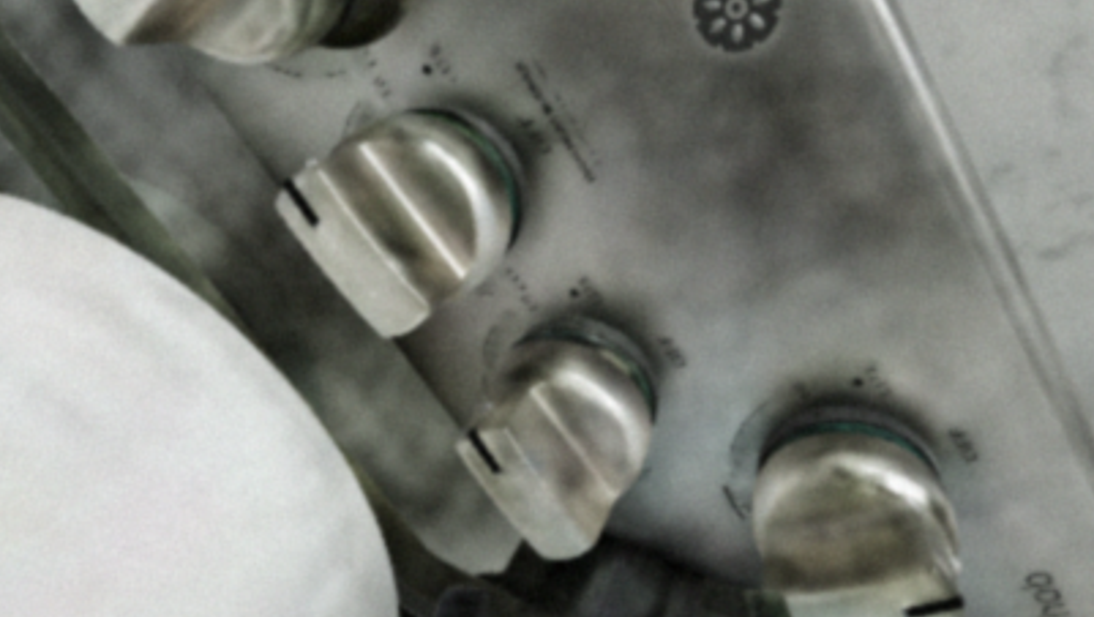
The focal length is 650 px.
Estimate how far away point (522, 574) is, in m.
0.192
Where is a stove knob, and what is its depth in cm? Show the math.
Position in the image: (544, 402)
Edge pixels: (506, 515), (605, 357)
Size in pixels = √((605 - 506)² + (515 - 357)²) = 186 px
Actual size ≈ 4.0 cm
Distance = focal length × actual size / size in pixels = 650 × 4.0 / 186 = 14.0 cm
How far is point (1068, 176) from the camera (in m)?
0.126
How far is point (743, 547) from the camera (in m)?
0.179
